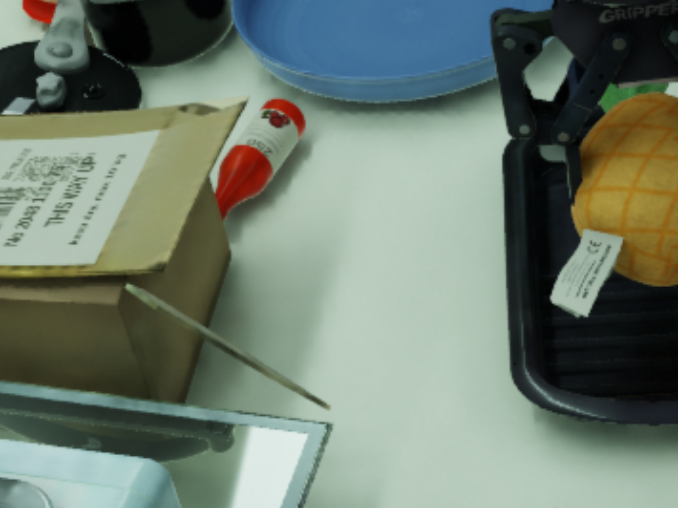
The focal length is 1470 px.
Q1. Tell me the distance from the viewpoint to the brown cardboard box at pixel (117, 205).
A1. About 75.2 cm.

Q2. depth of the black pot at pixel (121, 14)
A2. About 102.6 cm.

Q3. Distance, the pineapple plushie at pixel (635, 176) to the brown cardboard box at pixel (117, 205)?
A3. About 26.0 cm.

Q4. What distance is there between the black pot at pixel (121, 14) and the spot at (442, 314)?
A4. About 35.5 cm.

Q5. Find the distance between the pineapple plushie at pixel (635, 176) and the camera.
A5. About 70.6 cm.

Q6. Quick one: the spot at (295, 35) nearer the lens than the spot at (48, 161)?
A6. No.

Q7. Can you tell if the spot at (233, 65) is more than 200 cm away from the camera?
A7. No.

